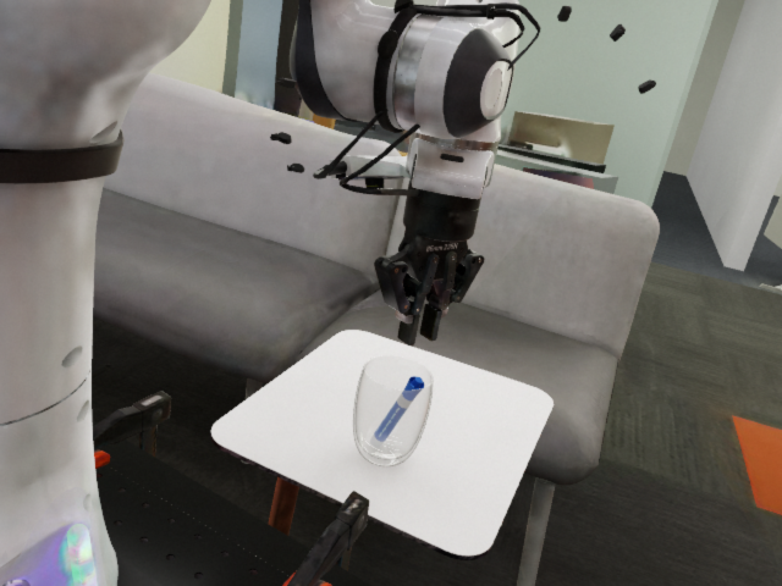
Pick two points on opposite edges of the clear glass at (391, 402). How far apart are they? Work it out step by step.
Actual size: about 13.0 cm
Opposite edges: (379, 466), (401, 356)
Size in pixels = sqrt((401 - 379)^2 + (466 - 356)^2) = 112 px
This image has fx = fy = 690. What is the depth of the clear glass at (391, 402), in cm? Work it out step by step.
Depth = focal length * actual size / size in pixels = 690 * 13.0 / 112 = 80.1 cm
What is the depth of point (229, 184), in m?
2.130
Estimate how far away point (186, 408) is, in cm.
195.4
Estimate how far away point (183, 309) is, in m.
1.609
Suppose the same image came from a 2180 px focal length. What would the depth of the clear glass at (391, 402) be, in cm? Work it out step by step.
Depth = focal length * actual size / size in pixels = 2180 * 13.0 / 112 = 253.0 cm
